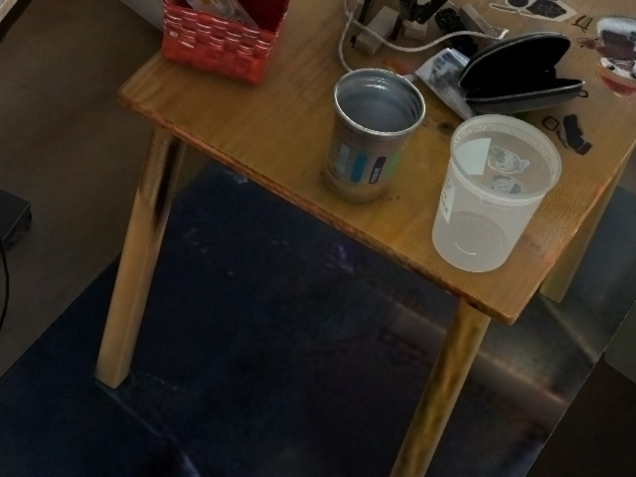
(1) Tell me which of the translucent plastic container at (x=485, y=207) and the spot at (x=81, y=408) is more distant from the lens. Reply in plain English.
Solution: Probably the spot at (x=81, y=408).
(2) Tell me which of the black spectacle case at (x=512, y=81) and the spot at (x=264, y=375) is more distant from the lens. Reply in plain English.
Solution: Probably the spot at (x=264, y=375).
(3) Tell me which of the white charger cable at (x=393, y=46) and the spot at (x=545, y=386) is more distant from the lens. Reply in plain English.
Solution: Probably the spot at (x=545, y=386).
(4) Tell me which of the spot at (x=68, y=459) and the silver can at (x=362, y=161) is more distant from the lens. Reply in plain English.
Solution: Probably the spot at (x=68, y=459).
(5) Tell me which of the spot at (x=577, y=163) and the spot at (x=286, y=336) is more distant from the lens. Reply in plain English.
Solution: Probably the spot at (x=286, y=336).
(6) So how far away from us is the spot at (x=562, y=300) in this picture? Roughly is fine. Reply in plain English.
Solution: Its depth is about 2.6 m.
